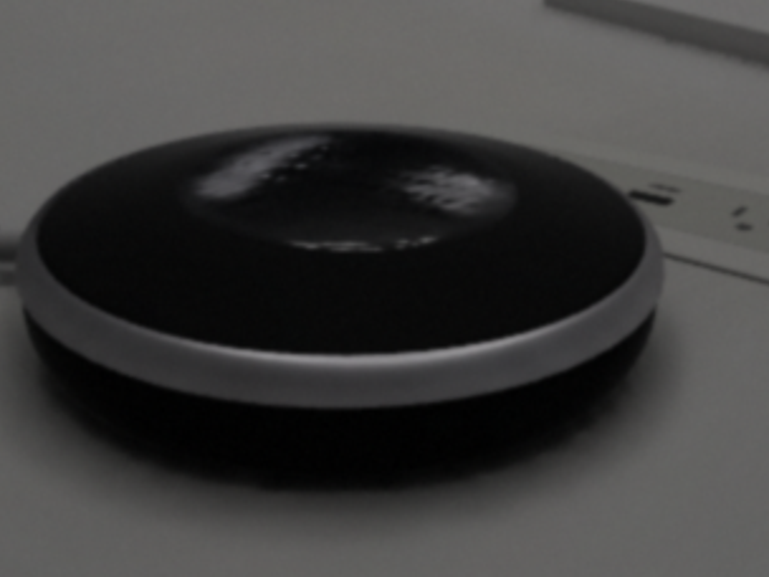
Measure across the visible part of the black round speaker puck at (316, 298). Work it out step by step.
Physical size ≈ 11.7 cm
Opposite edges: (20, 298), (657, 298)
Size in pixels = 657 - 20 = 637 px
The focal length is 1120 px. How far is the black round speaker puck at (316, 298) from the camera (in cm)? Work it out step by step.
Depth = focal length × physical size / size in pixels = 1120 × 11.7 / 637 = 20.6 cm
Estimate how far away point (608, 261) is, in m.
0.218
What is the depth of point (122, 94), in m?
0.406
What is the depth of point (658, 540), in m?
0.178
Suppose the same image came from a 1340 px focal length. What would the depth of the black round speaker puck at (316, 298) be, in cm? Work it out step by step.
Depth = focal length × physical size / size in pixels = 1340 × 11.7 / 637 = 24.6 cm
